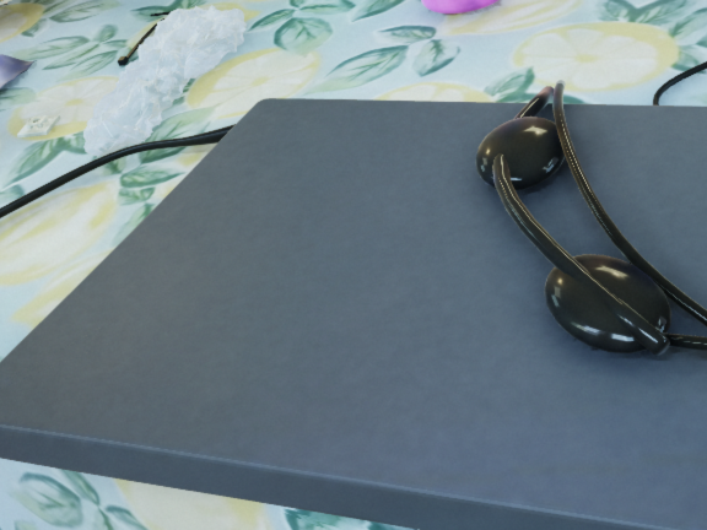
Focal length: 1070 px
Quick one: the spot at (x=71, y=434) or the small white square at (x=44, y=126), which is farther out from the camera?
Answer:
small white square at (x=44, y=126)
How far does the spot at (x=19, y=522) lie from the point of view of this shot in metres? Leave out the unit.
Answer:
0.479
What's the distance to the crumpled wrapper at (x=173, y=55) from the camera position in metres? Leave out the unit.
Answer:
0.589
distance camera the spot at (x=559, y=314)
Give it in metres. Leave out the unit.
Answer:
0.329
Is the spot at (x=613, y=179) nearer to the camera than the spot at (x=335, y=404), or the other way round?
Answer:
spot at (x=335, y=404)
Check whether the distance from the camera to the spot at (x=119, y=272) is below 0.2 m.
Answer:
Nope.
